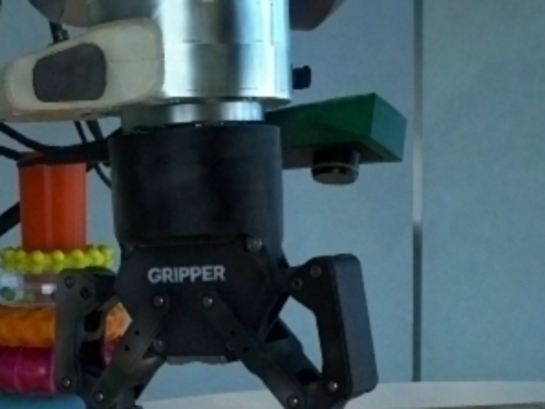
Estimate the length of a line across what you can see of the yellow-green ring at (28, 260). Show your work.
True size ≈ 6.3 cm
Edge pixels: (2, 259), (109, 256)
Size in the image = √((109 − 2)² + (259 − 256)²) = 107 px
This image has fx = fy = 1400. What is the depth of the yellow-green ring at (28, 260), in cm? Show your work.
Depth = focal length × true size ÷ size in the image = 1400 × 6.3 ÷ 107 = 82.4 cm
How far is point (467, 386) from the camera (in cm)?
113.9
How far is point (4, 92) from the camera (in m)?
0.573
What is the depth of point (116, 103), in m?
0.575
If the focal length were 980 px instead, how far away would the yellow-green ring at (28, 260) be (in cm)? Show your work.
Depth = focal length × true size ÷ size in the image = 980 × 6.3 ÷ 107 = 57.7 cm
